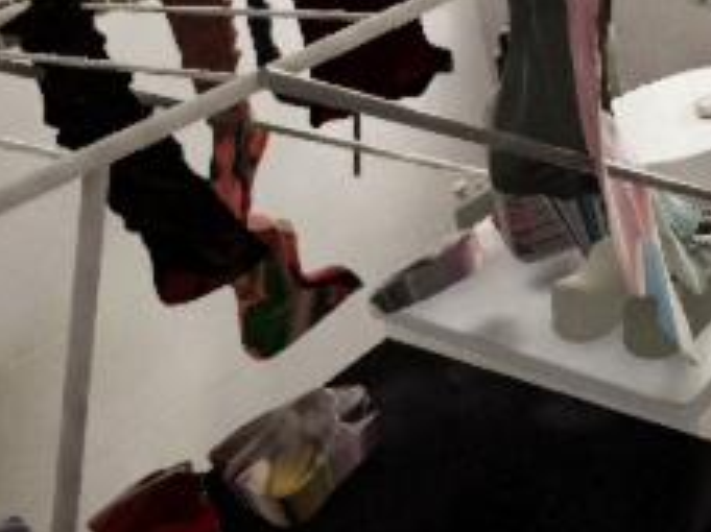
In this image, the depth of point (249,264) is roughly 124 centimeters.
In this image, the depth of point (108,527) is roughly 122 centimeters.
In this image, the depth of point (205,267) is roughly 124 centimeters.
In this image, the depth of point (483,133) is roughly 78 centimeters.
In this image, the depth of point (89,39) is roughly 102 centimeters.
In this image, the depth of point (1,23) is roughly 106 centimeters.
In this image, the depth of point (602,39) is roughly 129 centimeters.
